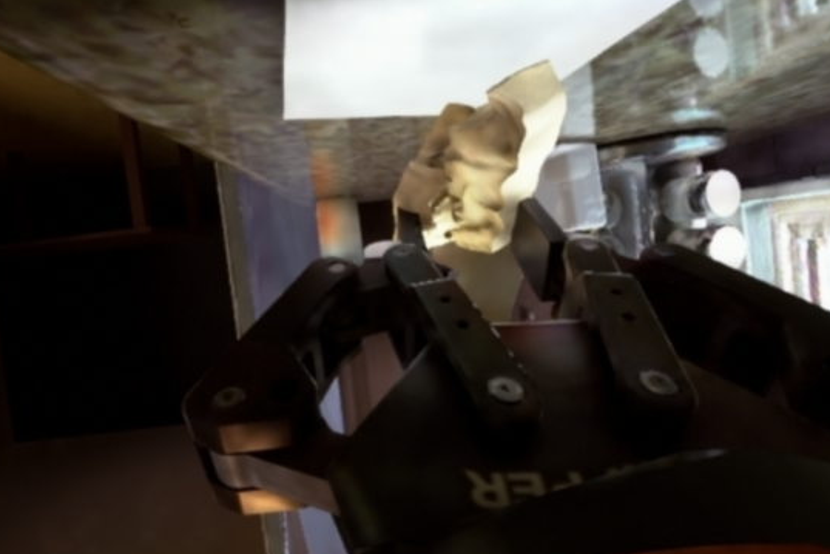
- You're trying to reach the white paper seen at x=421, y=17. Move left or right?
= left
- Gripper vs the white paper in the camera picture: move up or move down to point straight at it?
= up
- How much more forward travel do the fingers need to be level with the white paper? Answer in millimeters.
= 33
